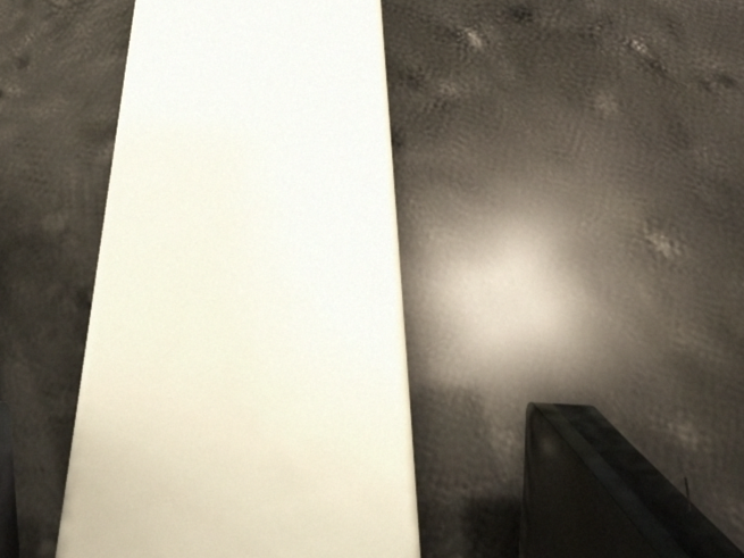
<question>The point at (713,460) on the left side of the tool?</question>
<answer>No.</answer>
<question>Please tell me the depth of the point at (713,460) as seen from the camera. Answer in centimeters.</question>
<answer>8.8</answer>
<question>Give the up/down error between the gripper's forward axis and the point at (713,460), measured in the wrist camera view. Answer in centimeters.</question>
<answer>0.5 down</answer>
